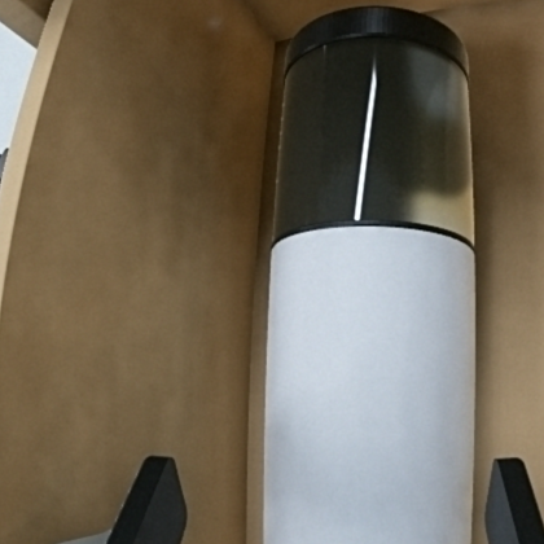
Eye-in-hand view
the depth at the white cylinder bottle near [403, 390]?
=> Approximately 134mm.
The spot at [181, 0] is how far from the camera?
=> Approximately 186mm.
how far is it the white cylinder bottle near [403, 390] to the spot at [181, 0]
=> Approximately 144mm.
